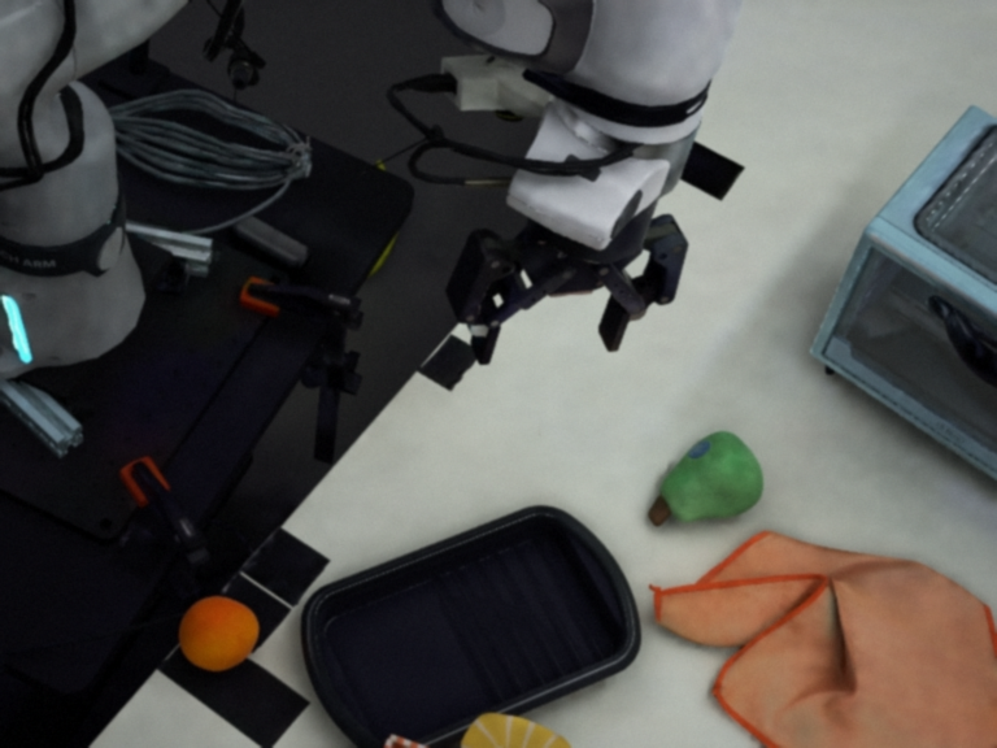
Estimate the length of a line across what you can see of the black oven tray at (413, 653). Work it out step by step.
True size ≈ 25.8 cm
Opposite edges: (315, 693), (624, 574)
Size in pixels = √((624 − 315)² + (693 − 574)²) = 331 px
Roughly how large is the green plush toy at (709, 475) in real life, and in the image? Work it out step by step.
True size ≈ 8.1 cm
Opposite edges: (662, 482), (761, 469)
Size in pixels = √((761 − 662)² + (482 − 469)²) = 100 px
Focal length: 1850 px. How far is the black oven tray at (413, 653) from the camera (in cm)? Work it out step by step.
Distance from the camera = focal length × true size ÷ size in pixels = 1850 × 25.8 ÷ 331 = 144.2 cm
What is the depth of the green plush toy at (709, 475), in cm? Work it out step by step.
Distance from the camera = focal length × true size ÷ size in pixels = 1850 × 8.1 ÷ 100 = 149.8 cm
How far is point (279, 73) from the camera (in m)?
2.78
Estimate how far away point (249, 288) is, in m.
1.60
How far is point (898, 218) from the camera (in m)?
1.45
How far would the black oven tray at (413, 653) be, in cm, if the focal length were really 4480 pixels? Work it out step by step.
Distance from the camera = focal length × true size ÷ size in pixels = 4480 × 25.8 ÷ 331 = 349.2 cm
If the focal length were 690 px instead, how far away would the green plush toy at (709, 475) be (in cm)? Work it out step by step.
Distance from the camera = focal length × true size ÷ size in pixels = 690 × 8.1 ÷ 100 = 55.9 cm
